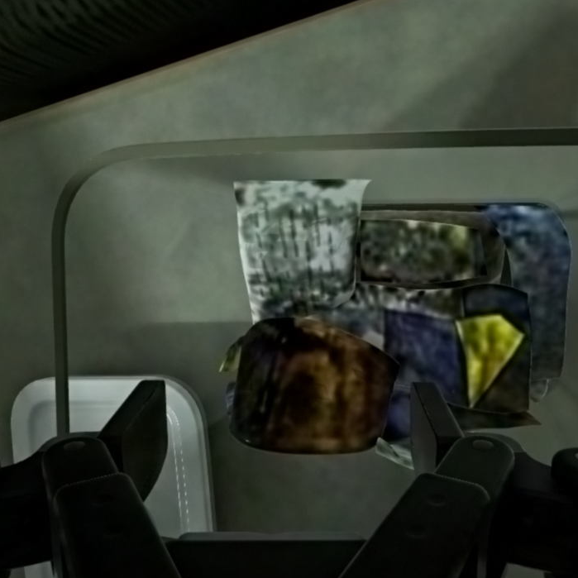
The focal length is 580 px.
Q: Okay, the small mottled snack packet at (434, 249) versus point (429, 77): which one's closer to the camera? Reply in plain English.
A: Pretty sure it's the small mottled snack packet at (434, 249).
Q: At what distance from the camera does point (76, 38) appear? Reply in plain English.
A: Around 41.2 cm.
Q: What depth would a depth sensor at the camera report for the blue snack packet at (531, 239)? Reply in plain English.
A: The blue snack packet at (531, 239) sits about 21.9 cm away.
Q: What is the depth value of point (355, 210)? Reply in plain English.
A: Somewhere near 20.1 cm.
